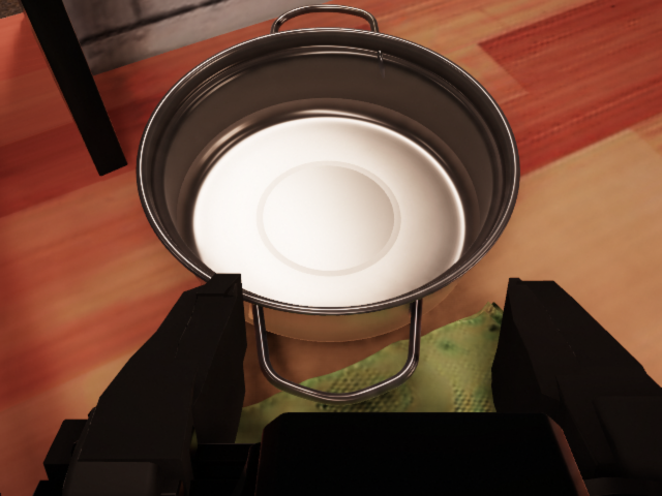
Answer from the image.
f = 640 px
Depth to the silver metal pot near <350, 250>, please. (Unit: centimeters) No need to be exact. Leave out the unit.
18
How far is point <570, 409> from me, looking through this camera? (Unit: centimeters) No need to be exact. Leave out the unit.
9
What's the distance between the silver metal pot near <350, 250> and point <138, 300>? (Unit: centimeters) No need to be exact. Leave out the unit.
6
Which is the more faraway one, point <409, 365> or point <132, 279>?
point <132, 279>
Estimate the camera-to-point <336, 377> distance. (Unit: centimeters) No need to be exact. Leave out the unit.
15
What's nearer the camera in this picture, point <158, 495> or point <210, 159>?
point <158, 495>
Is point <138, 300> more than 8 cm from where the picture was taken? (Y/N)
Y
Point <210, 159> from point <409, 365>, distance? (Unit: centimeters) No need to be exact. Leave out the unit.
10
